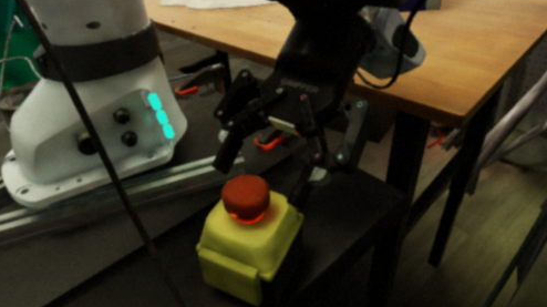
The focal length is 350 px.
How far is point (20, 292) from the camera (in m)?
0.342
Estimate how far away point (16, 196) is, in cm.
37.5
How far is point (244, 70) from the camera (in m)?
0.361
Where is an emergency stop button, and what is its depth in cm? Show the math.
Pixel: (261, 232)
Endpoints: (226, 292), (275, 192)
Size in the image = sqrt((275 - 226)^2 + (292 - 192)^2) = 111 px
Real size ≈ 10.0 cm
Distance from the camera = focal length * real size / size in the image = 350 * 10.0 / 111 = 31.5 cm
